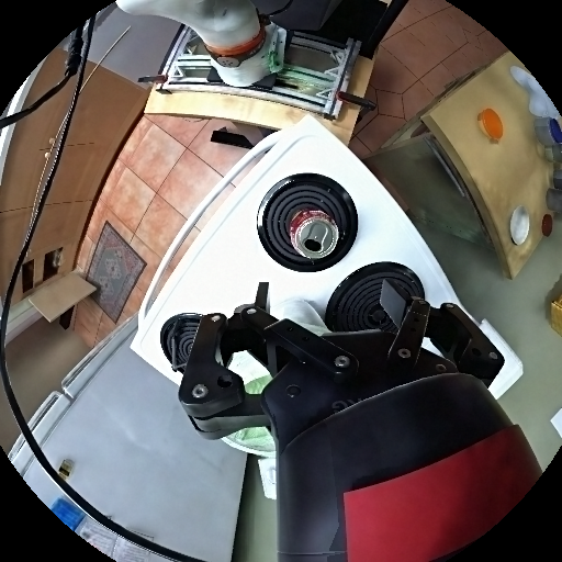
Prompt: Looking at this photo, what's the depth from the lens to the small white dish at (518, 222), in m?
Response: 0.348m.

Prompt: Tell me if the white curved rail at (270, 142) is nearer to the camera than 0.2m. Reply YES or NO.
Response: NO

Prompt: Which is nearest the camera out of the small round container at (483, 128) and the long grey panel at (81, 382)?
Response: The closer one is the small round container.

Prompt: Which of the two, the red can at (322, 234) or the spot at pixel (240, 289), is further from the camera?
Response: Probably the spot at pixel (240, 289).

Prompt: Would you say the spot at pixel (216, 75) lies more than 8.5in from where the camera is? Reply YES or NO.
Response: YES

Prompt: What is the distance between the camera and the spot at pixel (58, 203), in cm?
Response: About 85.3cm from the camera.

